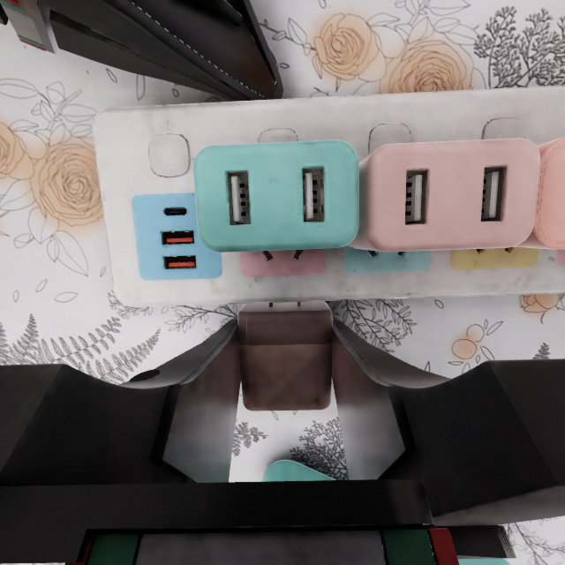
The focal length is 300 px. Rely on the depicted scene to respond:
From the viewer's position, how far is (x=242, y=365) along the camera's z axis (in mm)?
130

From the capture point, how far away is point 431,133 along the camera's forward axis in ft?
0.36

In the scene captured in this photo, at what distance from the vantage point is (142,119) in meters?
0.11

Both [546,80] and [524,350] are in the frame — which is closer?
[546,80]

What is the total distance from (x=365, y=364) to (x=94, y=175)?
15.1 centimetres

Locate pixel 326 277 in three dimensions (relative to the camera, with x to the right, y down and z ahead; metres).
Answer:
(0.018, -0.002, 0.120)

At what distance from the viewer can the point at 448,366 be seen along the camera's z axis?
157 millimetres

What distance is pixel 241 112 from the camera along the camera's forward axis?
0.11 m

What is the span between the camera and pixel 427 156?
69mm

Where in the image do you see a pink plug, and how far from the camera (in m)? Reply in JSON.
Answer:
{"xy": [271, 340], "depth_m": 0.126}

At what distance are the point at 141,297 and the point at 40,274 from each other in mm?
74

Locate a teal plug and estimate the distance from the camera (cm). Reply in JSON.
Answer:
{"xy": [288, 182], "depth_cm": 7.0}

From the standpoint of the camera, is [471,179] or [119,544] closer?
[119,544]

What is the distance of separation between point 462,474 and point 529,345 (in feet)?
0.51

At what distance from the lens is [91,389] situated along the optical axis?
1.54 inches

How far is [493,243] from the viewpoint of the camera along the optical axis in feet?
0.23

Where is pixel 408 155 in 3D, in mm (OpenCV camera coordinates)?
(29, -29, 69)

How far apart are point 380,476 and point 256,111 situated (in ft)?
0.40
